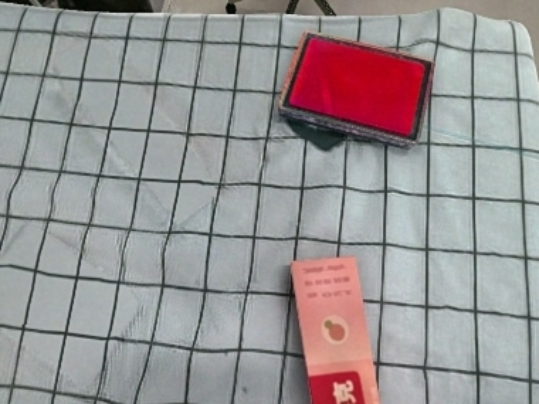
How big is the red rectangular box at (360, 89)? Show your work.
Physical size ≈ 12.6 cm
Edge pixels: (289, 72), (426, 106)
Size in the image = √((426 - 289)² + (106 - 72)²) = 141 px
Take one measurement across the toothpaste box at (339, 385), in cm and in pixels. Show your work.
Physical size ≈ 4.7 cm
Edge pixels: (309, 390), (375, 380)
Size in the image = √((375 - 309)² + (390 - 380)²) = 67 px
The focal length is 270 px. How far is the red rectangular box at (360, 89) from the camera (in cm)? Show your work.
Depth = focal length × physical size / size in the image = 270 × 12.6 / 141 = 24.1 cm
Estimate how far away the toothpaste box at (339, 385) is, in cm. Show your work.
Depth = focal length × physical size / size in the image = 270 × 4.7 / 67 = 18.9 cm
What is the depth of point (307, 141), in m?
0.245
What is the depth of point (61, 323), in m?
0.230
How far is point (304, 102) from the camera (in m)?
0.238
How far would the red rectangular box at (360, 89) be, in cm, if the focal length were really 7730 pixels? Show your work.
Depth = focal length × physical size / size in the image = 7730 × 12.6 / 141 = 690.8 cm
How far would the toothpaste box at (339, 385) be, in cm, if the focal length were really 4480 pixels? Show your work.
Depth = focal length × physical size / size in the image = 4480 × 4.7 / 67 = 314.3 cm
